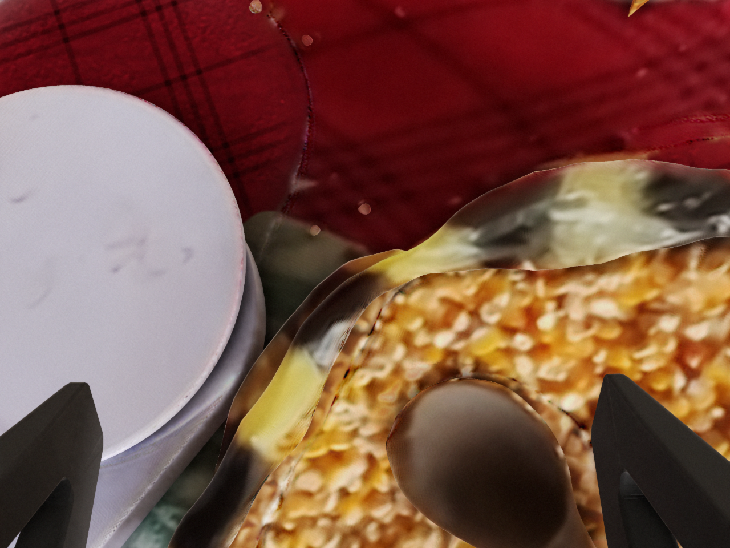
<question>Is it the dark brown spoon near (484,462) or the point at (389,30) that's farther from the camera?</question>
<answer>the point at (389,30)</answer>
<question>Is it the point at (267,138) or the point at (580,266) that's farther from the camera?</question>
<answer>the point at (267,138)</answer>
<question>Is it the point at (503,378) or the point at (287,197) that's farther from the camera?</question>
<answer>the point at (287,197)</answer>
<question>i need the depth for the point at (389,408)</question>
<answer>27.9 centimeters</answer>
